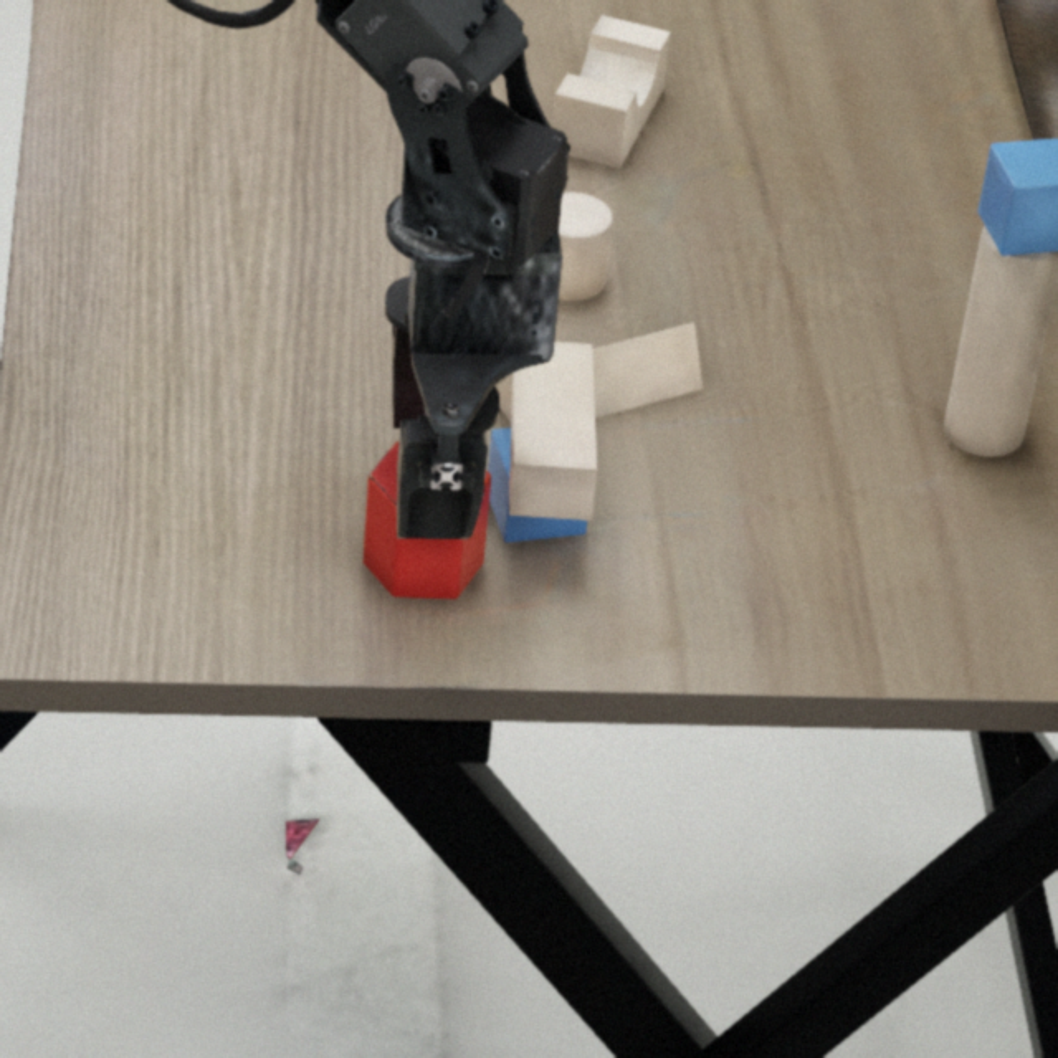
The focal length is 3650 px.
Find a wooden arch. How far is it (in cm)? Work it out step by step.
Pixel: (607, 133)
Endpoints: (581, 72), (651, 110)
Size in pixels = √((651 − 581)² + (110 − 72)²) = 80 px
Real size ≈ 3.2 cm
Distance from the camera = focal length × real size ÷ size in pixels = 3650 × 3.2 ÷ 80 = 146.0 cm
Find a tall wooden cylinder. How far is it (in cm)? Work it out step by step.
Pixel: (1015, 305)
Endpoints: (960, 336), (1041, 352)
Size in pixels = √((1041 − 960)² + (352 − 336)²) = 83 px
Real size ≈ 2.9 cm
Distance from the camera = focal length × real size ÷ size in pixels = 3650 × 2.9 ÷ 83 = 127.5 cm
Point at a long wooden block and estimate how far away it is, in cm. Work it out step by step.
Pixel: (543, 402)
Endpoints: (511, 431), (594, 431)
Size in pixels = 594 − 511 = 83 px
Real size ≈ 2.9 cm
Distance from the camera = focal length × real size ÷ size in pixels = 3650 × 2.9 ÷ 83 = 127.5 cm
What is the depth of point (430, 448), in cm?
118.1
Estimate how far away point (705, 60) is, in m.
1.522
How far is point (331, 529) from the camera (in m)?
1.282
